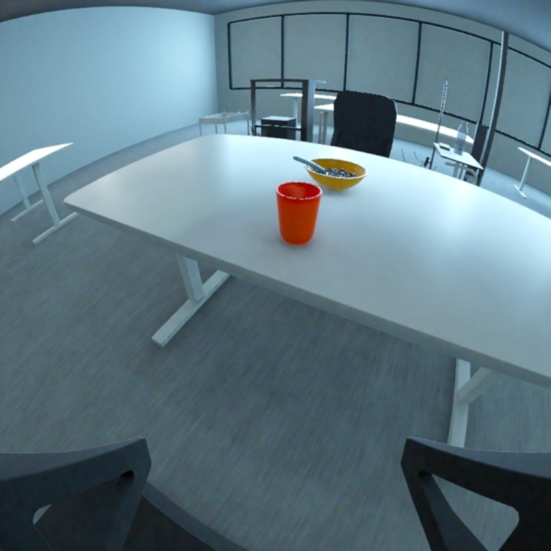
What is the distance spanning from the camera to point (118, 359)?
3.406ft

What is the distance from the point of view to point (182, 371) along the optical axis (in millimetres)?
1023

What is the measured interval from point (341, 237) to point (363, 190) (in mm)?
238

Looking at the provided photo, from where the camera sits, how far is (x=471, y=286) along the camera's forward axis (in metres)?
0.35

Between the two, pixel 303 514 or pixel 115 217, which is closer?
pixel 115 217

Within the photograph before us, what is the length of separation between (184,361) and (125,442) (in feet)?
3.56

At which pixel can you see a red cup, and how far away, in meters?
[294,212], 0.379 meters

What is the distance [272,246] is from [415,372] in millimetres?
955

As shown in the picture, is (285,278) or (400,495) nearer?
(285,278)

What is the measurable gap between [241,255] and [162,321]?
98.7 cm

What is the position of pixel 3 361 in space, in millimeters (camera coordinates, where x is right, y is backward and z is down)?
(-1549, -915, 489)

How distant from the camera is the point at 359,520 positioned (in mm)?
579

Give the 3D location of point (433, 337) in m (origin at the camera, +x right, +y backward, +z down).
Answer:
(0.196, -0.287, 0.077)

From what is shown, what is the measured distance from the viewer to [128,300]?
1.32m

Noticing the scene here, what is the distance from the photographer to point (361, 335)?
1165 mm

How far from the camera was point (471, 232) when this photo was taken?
18.94 inches

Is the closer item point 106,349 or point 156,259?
point 106,349

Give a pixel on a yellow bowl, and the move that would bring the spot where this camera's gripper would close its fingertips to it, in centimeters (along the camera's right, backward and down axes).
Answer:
[324, 182], offset (10.8, -48.0, -27.3)

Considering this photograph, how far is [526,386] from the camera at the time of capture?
845 millimetres
